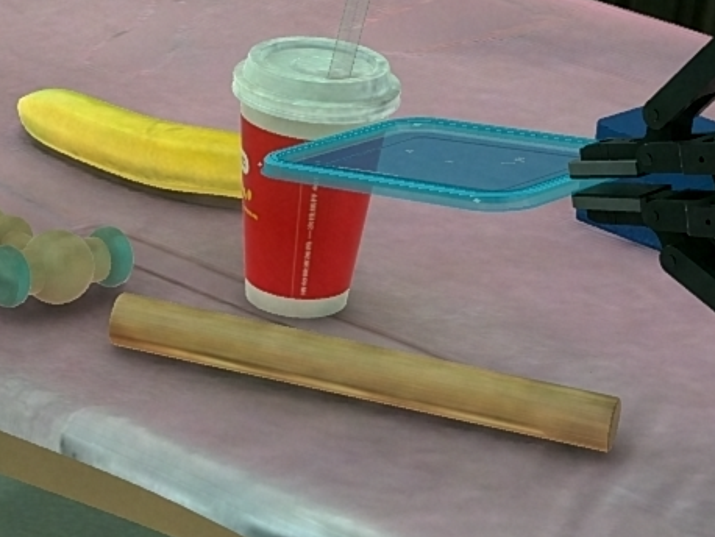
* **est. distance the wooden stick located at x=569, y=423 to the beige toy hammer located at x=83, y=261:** 0.8 feet
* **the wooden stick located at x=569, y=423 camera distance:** 4.0 feet
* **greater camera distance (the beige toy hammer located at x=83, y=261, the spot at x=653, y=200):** the beige toy hammer located at x=83, y=261
